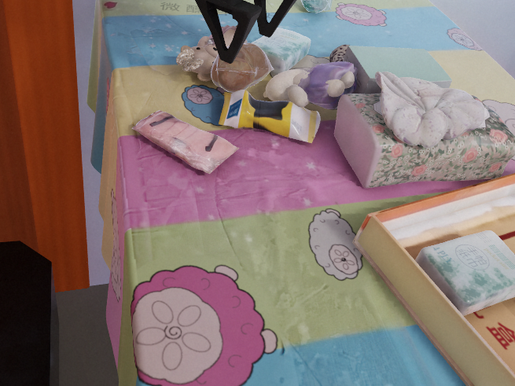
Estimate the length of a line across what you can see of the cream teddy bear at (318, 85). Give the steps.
Actual size ~ 9.9 cm
Edge pixels: (266, 85), (356, 85)
Size in the image = 356 - 266 = 90 px
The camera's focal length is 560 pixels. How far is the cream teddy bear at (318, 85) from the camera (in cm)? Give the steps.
Distance = focal length * actual size / size in the image = 560 * 9.9 / 90 = 61.6 cm
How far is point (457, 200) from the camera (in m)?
0.512
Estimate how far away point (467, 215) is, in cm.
52.5
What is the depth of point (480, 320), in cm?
43.3
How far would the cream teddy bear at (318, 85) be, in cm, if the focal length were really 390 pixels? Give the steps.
Distance = focal length * actual size / size in the image = 390 * 9.9 / 90 = 42.9 cm
